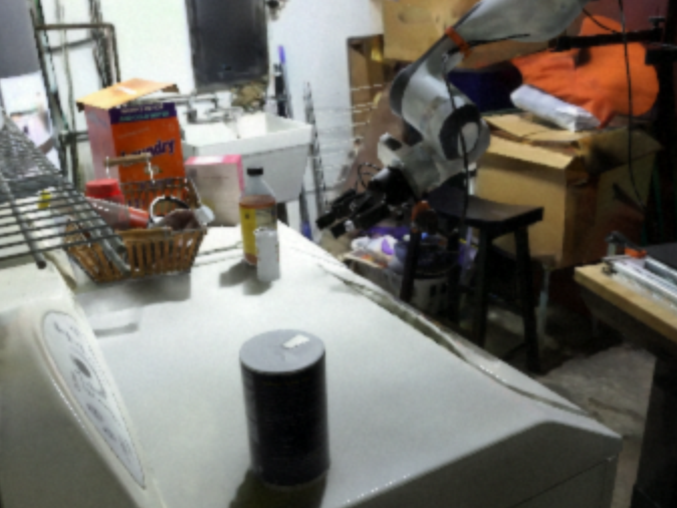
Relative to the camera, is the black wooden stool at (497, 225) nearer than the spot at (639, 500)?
nope
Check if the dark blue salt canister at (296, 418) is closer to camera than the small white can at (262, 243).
yep
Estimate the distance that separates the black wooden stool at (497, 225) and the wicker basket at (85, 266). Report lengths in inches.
~55.0 in
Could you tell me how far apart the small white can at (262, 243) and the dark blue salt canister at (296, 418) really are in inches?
~20.8 in
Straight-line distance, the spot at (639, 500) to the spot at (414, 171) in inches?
~34.4 in
